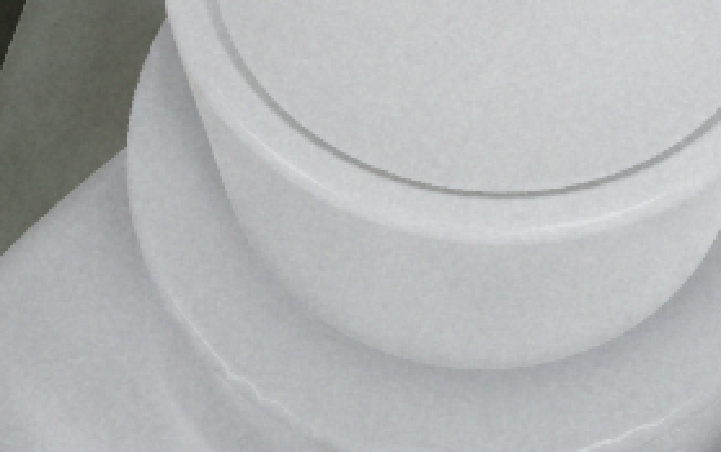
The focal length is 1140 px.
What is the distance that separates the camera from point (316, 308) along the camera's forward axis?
93 millimetres

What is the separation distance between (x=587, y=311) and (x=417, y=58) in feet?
0.07

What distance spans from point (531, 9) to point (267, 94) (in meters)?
0.02

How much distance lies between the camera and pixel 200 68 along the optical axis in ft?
0.24

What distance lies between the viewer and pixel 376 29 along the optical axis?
0.251ft

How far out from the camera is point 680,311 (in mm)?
94

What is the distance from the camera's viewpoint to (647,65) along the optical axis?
7.4 centimetres

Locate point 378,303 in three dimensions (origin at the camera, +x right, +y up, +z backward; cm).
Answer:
(0.1, -0.6, -8.3)

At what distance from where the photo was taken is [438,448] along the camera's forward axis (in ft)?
0.30

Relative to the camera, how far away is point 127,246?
13.1cm

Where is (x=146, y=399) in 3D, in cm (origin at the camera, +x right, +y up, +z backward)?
(-2.3, -1.9, -12.6)

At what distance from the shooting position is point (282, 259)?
88 mm

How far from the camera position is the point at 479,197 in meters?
0.07

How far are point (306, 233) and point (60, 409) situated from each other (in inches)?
2.46

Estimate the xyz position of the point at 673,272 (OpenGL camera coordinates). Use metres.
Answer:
(0.023, -0.003, -0.084)

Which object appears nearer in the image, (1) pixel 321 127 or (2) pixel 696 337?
(1) pixel 321 127

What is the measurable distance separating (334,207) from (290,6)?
0.02m
